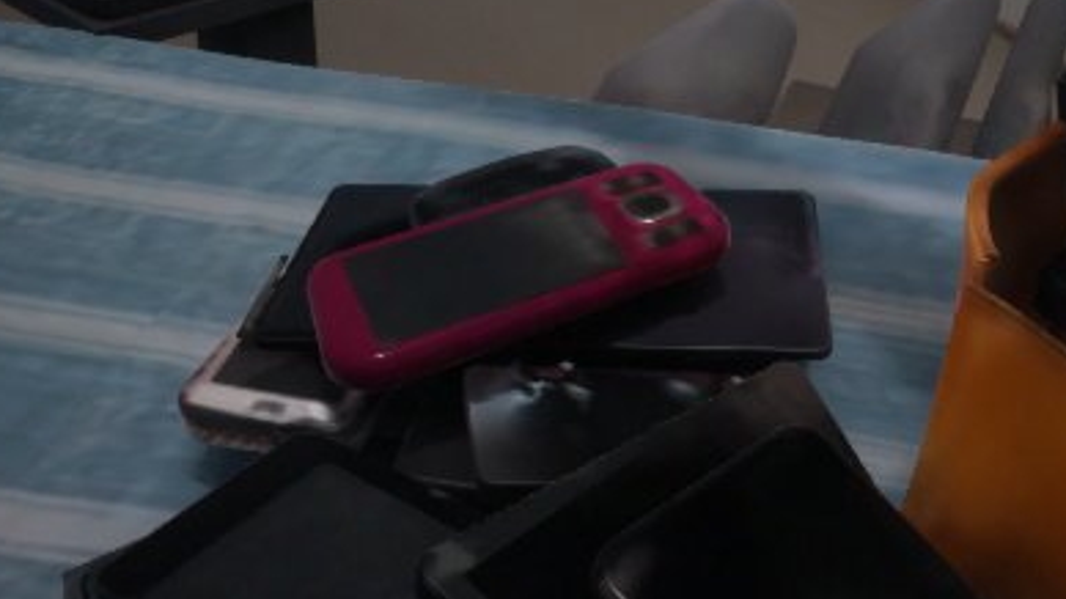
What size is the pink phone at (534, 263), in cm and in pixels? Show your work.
Actual size ≈ 11.2 cm
Opposite edges: (316, 336), (714, 204)
Apparent size = √((714 − 316)² + (336 − 204)²) = 419 px
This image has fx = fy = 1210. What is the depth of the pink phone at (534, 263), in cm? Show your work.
Depth = focal length × actual size ÷ apparent size = 1210 × 11.2 ÷ 419 = 32.3 cm
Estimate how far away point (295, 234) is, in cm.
41.4
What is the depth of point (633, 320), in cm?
33.0
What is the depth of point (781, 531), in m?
0.257
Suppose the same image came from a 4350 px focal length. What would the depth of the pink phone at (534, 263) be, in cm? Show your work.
Depth = focal length × actual size ÷ apparent size = 4350 × 11.2 ÷ 419 = 116.3 cm
